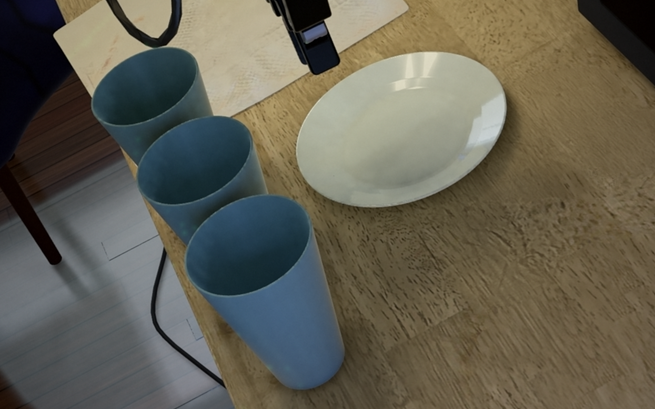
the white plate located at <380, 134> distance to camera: 1102 millimetres
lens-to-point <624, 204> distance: 977 millimetres
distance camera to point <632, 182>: 989 millimetres
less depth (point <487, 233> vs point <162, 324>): point <487, 233>
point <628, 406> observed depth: 861 millimetres
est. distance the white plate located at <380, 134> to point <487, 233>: 149 millimetres
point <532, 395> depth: 890 millimetres
